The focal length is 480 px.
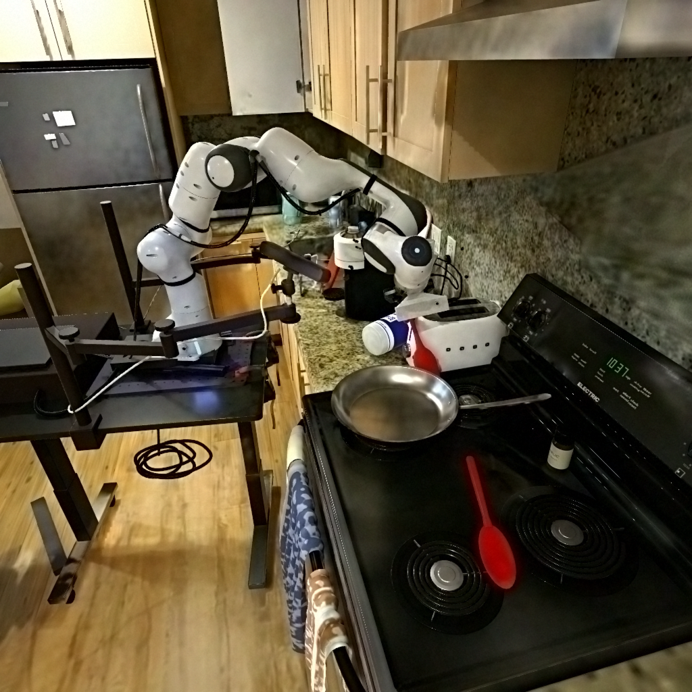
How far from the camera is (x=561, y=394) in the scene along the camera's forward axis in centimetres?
112.7

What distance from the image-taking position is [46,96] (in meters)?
2.144

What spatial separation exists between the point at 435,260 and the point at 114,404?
969mm

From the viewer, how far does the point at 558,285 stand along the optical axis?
1199 millimetres

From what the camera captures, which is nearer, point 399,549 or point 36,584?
point 399,549

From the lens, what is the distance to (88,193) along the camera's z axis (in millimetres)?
2374

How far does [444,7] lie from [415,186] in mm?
1088

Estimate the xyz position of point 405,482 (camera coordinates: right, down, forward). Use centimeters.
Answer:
(12.9, 29.3, 103.0)

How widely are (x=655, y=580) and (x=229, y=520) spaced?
5.400ft

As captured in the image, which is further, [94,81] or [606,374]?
[94,81]

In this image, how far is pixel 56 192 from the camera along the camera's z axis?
2344 mm

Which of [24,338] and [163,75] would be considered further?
[163,75]

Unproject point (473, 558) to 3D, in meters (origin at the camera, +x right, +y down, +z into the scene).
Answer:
(0.227, 0.379, 0.855)

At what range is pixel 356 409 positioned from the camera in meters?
1.220

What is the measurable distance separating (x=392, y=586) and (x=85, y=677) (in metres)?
1.335

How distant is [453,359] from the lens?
138.8 cm

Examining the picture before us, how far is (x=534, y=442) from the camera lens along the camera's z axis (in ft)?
3.679
